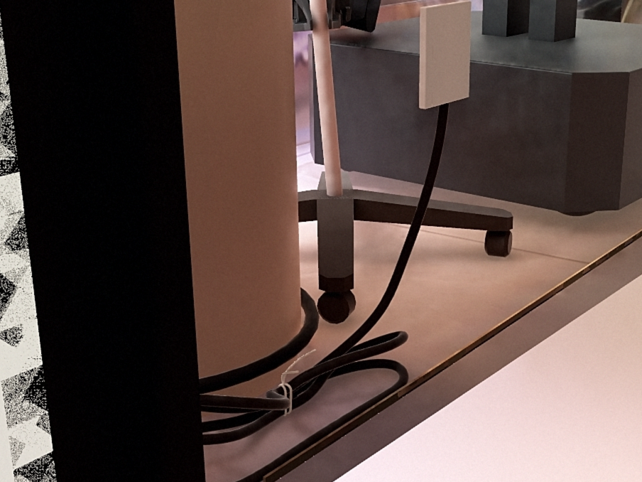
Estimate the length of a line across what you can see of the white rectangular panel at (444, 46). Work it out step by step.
Actual size ≈ 9.7 cm
Opposite edges: (444, 103), (445, 3)
Size in the image = √((445 − 444)² + (103 − 3)²) = 100 px
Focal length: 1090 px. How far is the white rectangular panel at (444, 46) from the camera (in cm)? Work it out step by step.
Distance = focal length × actual size ÷ size in the image = 1090 × 9.7 ÷ 100 = 105.7 cm
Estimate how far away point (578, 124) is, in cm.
160.2
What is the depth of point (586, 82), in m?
1.58
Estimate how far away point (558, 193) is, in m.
1.64
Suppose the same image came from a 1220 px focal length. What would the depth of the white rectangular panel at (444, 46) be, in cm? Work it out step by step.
Distance = focal length × actual size ÷ size in the image = 1220 × 9.7 ÷ 100 = 118.3 cm
